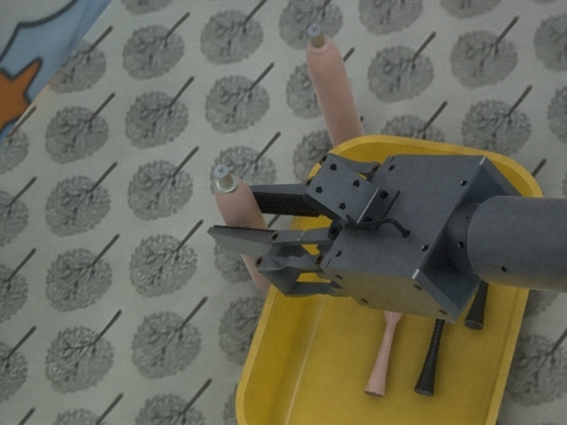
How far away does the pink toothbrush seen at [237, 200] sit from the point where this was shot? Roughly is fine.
90 centimetres
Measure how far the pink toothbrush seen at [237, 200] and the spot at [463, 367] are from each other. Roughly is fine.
19 centimetres
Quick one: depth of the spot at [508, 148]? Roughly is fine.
103 centimetres
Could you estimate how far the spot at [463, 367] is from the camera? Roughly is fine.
96 centimetres
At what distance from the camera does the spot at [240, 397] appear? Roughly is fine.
91 centimetres
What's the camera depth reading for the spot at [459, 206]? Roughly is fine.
76 centimetres
